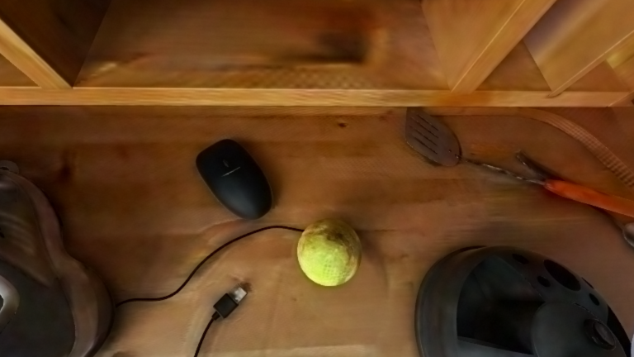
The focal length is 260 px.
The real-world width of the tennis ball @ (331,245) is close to 0.060 m.
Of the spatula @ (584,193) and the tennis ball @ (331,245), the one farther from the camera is the spatula.
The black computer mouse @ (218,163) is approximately 0.059 m in width.
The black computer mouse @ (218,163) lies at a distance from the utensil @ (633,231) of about 0.509 m.
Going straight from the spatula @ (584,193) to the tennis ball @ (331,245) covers 0.330 m.
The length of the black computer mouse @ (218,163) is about 0.107 m.
